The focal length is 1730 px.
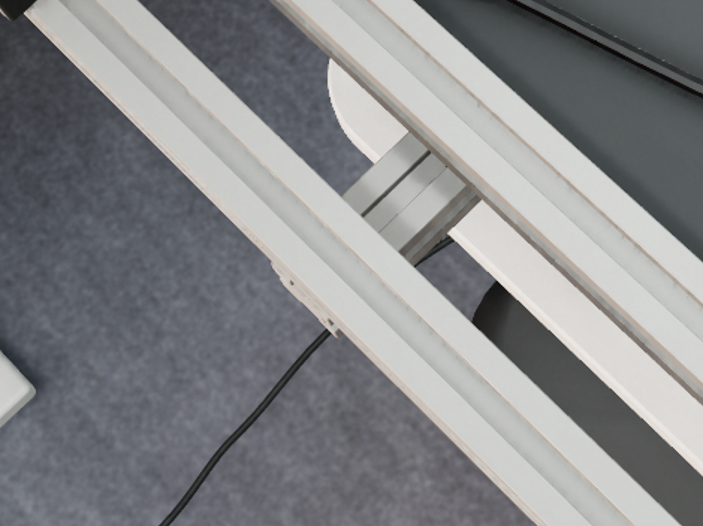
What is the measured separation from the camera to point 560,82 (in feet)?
2.016

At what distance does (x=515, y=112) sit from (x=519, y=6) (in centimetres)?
5.2

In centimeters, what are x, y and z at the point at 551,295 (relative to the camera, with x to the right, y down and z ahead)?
(10.5, 1.7, 90.6)

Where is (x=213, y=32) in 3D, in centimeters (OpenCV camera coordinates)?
(-12.0, -20.1, 149.9)

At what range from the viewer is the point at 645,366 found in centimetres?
88.9

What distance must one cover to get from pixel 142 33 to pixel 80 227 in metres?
0.867

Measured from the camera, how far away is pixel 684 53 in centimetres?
61.2

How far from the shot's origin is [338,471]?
1.382 metres

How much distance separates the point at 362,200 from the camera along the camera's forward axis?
0.618 metres

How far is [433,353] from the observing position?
1.883 feet

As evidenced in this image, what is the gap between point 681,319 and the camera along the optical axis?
1.859ft

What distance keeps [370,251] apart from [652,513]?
0.127m

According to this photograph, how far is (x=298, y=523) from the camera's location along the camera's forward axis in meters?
1.375

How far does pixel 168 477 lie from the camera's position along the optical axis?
1.398 meters

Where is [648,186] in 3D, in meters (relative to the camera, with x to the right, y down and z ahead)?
(0.104, -0.027, 0.600)
